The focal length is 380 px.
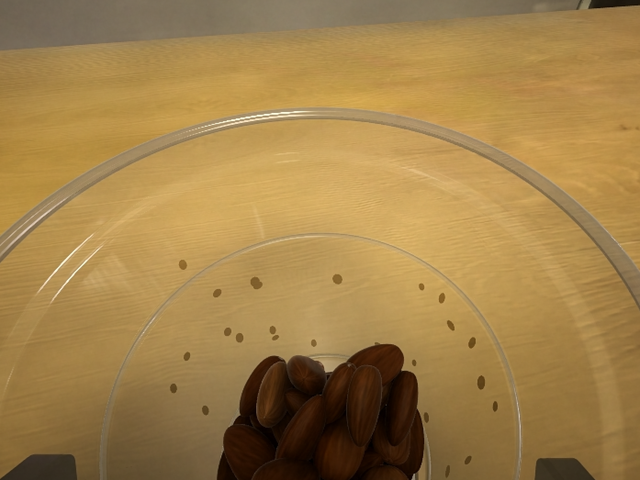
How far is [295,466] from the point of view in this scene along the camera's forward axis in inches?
3.87

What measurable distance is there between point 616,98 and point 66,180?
0.442m

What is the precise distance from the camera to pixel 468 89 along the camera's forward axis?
337 millimetres

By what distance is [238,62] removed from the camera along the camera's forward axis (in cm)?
39.2

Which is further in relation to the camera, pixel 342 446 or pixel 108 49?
pixel 108 49

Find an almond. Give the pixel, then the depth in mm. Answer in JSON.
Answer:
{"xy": [339, 439], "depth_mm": 105}

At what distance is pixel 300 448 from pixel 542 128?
298mm

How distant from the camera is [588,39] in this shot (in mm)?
404

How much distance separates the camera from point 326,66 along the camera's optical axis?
1.244 ft

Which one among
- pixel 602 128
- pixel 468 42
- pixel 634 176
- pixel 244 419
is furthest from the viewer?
pixel 468 42

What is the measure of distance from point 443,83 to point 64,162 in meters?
0.317

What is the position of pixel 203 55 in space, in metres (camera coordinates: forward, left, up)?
(0.407, 0.119, 0.191)

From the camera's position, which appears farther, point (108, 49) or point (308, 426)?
point (108, 49)

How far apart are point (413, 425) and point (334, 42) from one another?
0.406 metres

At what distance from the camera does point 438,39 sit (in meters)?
0.416

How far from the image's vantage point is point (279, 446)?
0.337 ft

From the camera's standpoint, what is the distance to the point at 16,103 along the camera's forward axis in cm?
35.0

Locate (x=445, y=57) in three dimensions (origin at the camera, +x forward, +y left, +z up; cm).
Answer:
(38.5, -13.1, 18.7)
